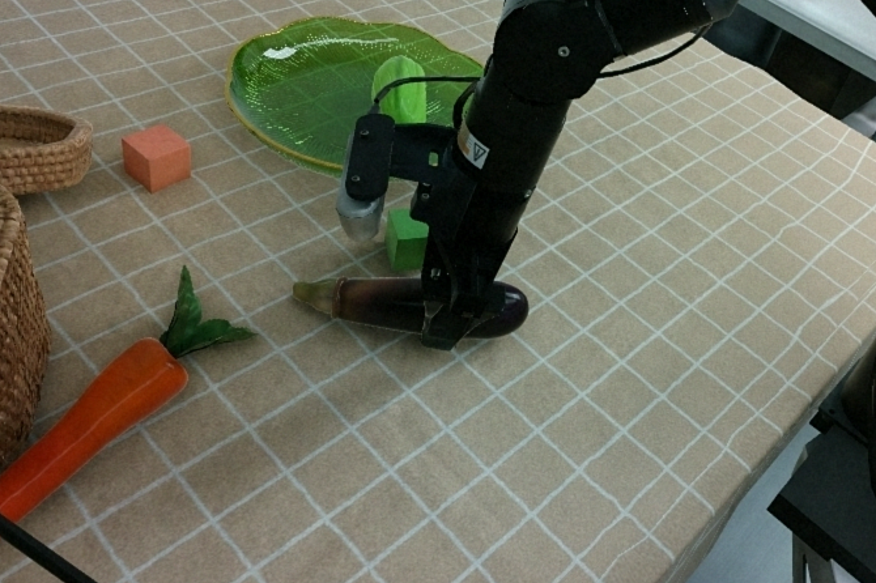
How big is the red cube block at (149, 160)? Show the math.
Real size ≈ 5.5 cm
Opposite edges: (125, 169), (190, 147)
Size in the image = √((190 - 125)² + (169 - 147)²) = 69 px
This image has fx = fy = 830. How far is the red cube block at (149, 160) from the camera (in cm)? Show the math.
Depth = focal length · real size / size in the image = 830 · 5.5 / 69 = 66.2 cm
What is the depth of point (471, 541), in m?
0.49
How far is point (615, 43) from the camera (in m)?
0.43
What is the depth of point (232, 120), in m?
0.73
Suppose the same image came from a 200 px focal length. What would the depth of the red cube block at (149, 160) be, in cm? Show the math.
Depth = focal length · real size / size in the image = 200 · 5.5 / 69 = 15.9 cm
